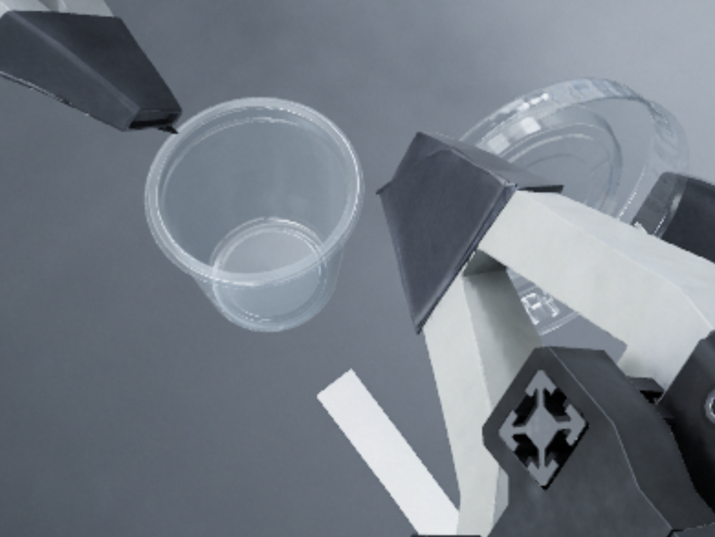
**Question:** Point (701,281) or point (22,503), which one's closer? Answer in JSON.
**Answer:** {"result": "point (701,281)"}

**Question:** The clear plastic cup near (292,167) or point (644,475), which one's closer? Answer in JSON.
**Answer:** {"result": "point (644,475)"}

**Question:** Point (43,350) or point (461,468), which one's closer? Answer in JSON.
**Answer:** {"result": "point (461,468)"}

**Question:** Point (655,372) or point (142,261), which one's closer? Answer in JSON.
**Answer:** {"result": "point (655,372)"}

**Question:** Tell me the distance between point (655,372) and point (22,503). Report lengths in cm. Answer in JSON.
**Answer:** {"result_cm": 29.8}

